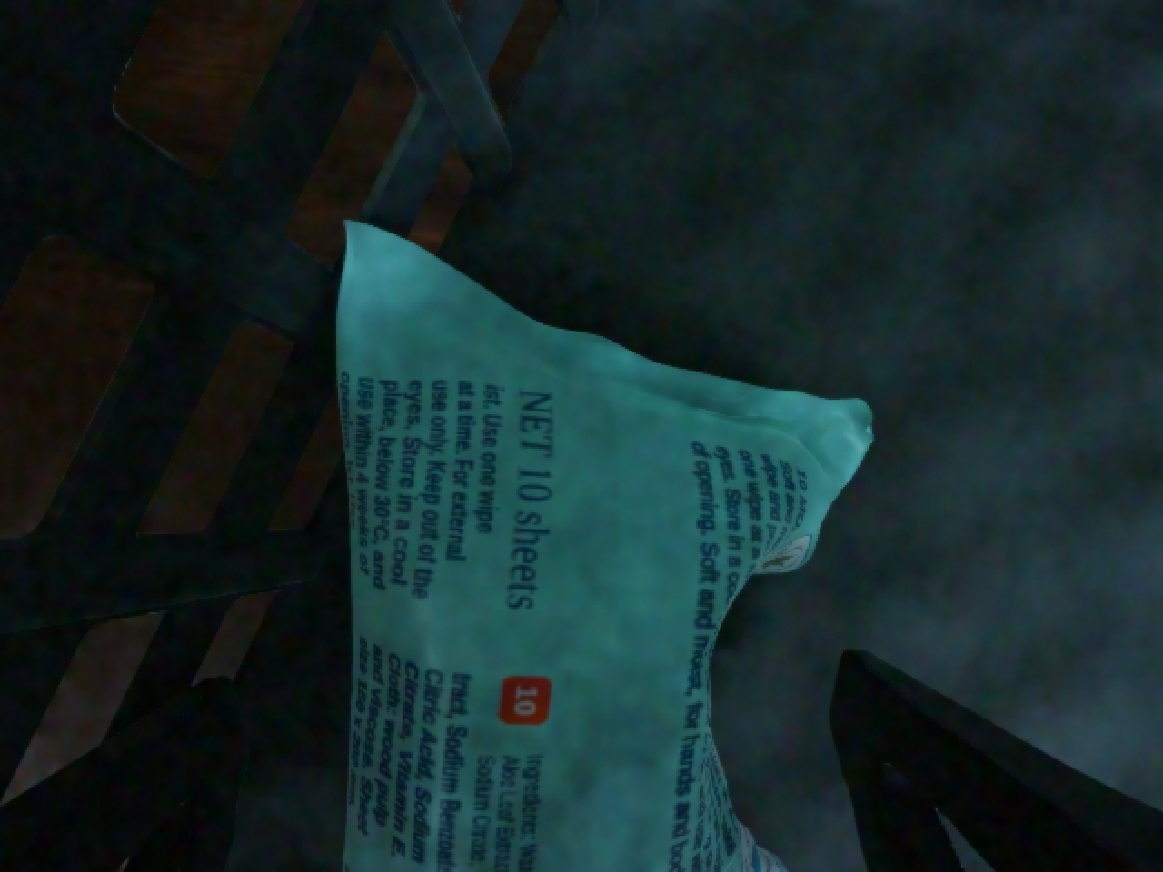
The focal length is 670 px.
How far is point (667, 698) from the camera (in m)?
0.067
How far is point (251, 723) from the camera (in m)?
0.112
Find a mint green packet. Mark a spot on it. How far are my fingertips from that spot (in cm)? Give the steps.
Where the fingertips would meet: at (546, 704), depth ≈ 9.6 cm
Mint green packet: at (556, 593), depth ≈ 6.6 cm
Ahead = object depth - fingertip depth = 6.6 - 9.6 = -3.0 cm
Right of the fingertips ≈ 0.3 cm
Down from the fingertips ≈ -2.3 cm
Straight-line distance = √(ahead² + right² + down²) = √((-3.0)² + 0.3² + (-2.3)²) = 3.8 cm
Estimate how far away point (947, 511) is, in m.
0.118
